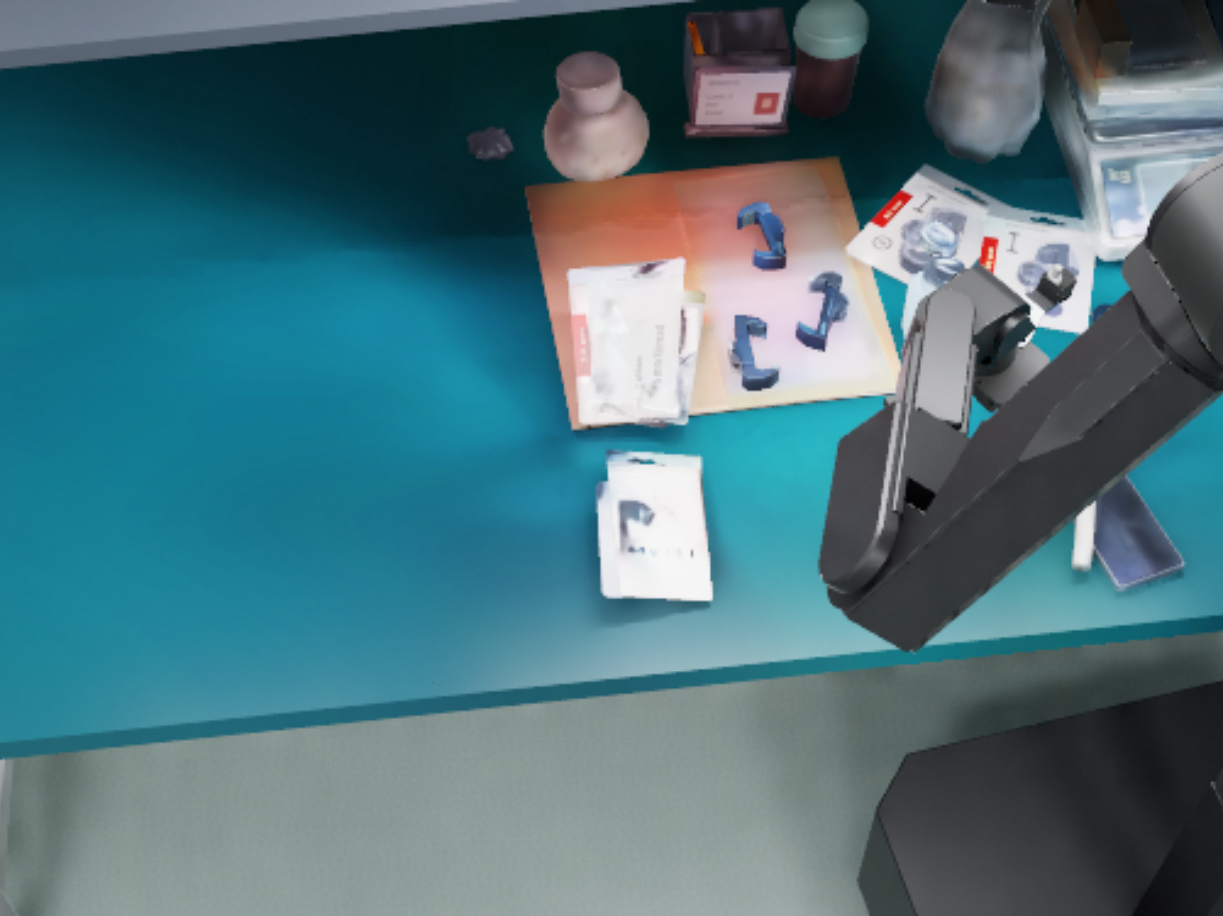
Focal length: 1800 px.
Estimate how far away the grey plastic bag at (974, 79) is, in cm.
199.5
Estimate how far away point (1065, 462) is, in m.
1.294
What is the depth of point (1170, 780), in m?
2.155
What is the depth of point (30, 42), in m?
1.624
